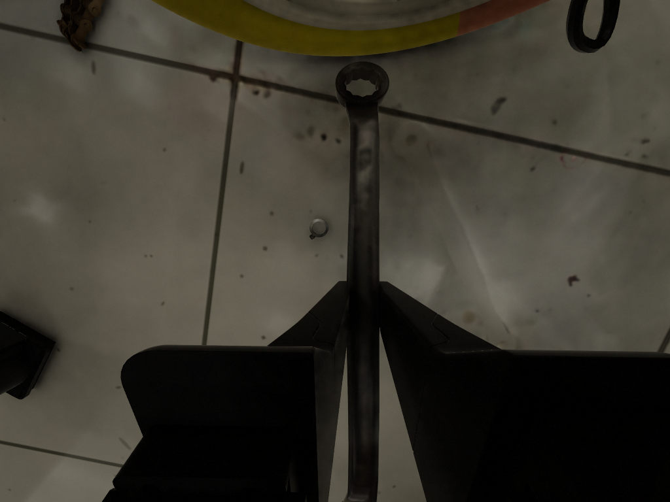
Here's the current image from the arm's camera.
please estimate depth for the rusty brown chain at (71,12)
roughly 17.9 centimetres
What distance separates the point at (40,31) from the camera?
roughly 19.0 centimetres
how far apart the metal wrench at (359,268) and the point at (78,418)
roughly 35.1 centimetres
